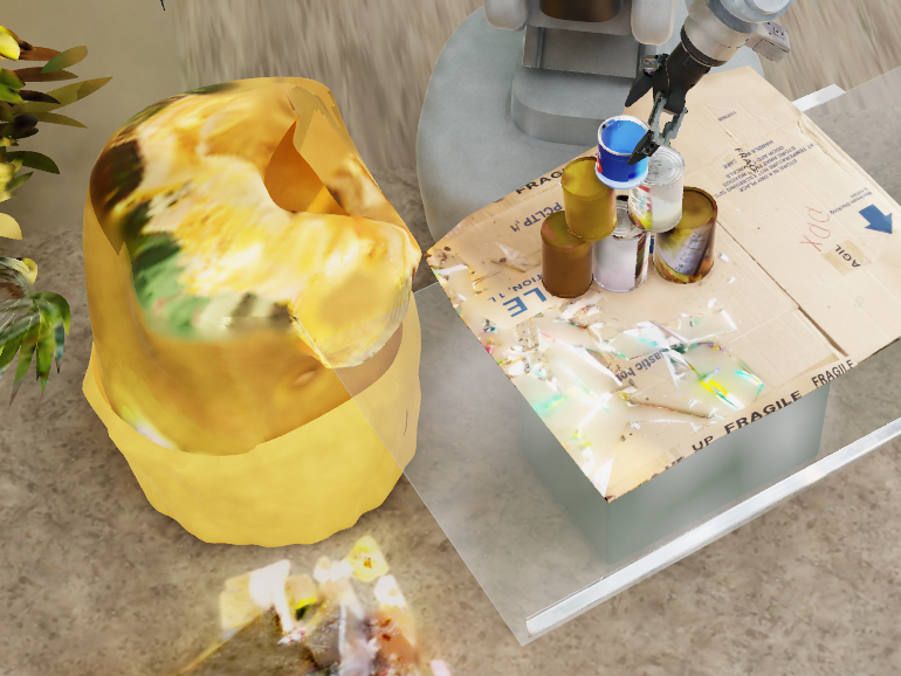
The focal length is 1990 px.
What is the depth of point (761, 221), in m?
2.808
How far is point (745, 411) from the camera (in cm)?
260.7
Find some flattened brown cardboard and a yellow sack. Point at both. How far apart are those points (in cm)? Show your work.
Flattened brown cardboard: pixel (805, 285), depth ≈ 273.6 cm
Yellow sack: pixel (260, 232), depth ≈ 260.1 cm
Offset across the image ≈ 73.0 cm
Depth offset = 273.6 - 260.1 = 13.5 cm
Total distance = √(offset across the image² + depth offset²) = √(73.0² + 13.5²) = 74.2 cm
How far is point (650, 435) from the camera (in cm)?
258.0
